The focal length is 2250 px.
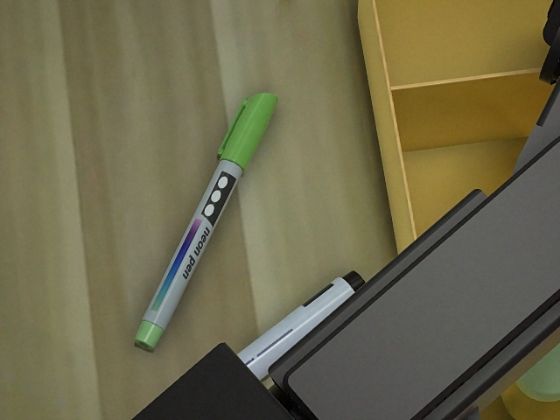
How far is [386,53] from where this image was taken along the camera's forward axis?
110.6cm

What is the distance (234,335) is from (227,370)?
0.260 meters

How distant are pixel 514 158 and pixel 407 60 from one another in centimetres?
7.2

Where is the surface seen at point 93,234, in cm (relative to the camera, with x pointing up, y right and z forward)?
(-1.2, -8.9, 107.3)

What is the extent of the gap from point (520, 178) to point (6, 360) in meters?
0.346

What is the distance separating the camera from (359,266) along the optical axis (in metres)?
1.070

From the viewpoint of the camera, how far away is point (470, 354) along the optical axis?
0.778m

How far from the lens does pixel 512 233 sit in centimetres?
78.6

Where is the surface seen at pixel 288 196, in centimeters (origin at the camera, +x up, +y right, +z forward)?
(0.7, 0.4, 108.2)

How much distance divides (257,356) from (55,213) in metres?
0.125

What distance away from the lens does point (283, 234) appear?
3.526ft

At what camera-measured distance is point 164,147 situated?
1.090 meters

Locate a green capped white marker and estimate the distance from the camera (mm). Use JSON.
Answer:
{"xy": [178, 283], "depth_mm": 1053}

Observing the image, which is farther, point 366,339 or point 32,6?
point 32,6

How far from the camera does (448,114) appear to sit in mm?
1050

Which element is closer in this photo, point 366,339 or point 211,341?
point 366,339

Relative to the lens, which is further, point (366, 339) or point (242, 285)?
point (242, 285)

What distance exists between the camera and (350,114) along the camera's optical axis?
1.097 m
